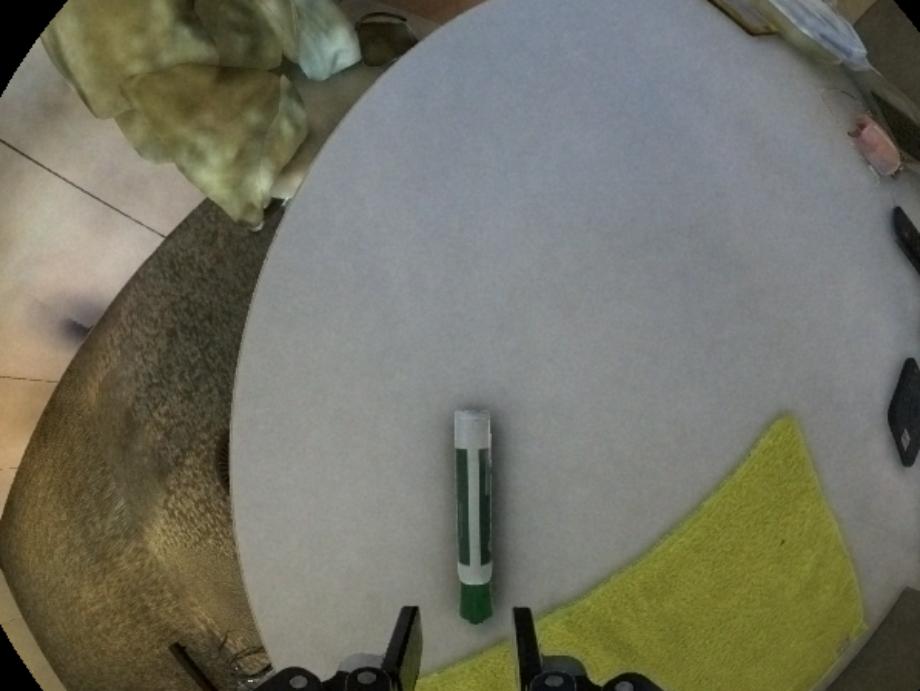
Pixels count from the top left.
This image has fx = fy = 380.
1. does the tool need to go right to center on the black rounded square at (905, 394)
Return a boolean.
true
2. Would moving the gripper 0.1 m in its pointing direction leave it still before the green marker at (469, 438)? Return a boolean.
false
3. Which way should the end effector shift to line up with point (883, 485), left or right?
right
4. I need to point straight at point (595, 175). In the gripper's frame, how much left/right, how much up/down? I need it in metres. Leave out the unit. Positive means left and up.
-0.078, 0.216
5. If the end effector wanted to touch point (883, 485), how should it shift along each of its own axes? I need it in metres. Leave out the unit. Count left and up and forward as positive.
-0.374, -0.016, 0.073
